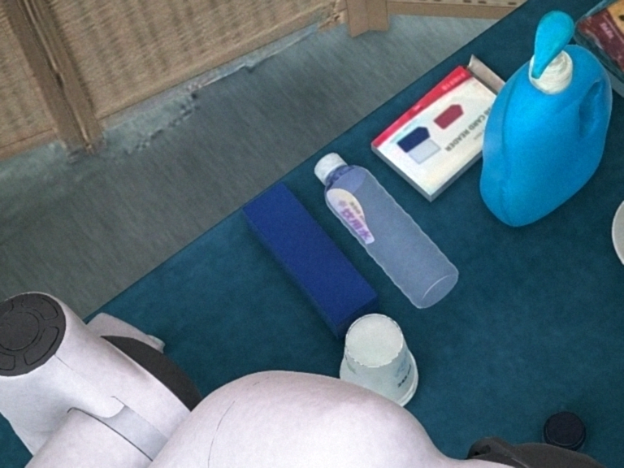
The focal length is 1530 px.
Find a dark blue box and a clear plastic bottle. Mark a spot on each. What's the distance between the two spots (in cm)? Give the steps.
Dark blue box: at (318, 265), depth ~ 150.7 cm
Clear plastic bottle: at (366, 197), depth ~ 151.7 cm
Gap in the image plane ~ 8.2 cm
Depth gap = 151.7 - 150.7 = 1.0 cm
Distance = sqrt(gap in the image plane**2 + depth gap**2) = sqrt(8.2**2 + 1.0**2) = 8.3 cm
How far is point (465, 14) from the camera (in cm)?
248.7
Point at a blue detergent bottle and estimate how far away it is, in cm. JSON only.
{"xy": [518, 180], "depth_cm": 145.2}
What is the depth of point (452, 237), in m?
1.551
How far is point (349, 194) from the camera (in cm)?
151.8
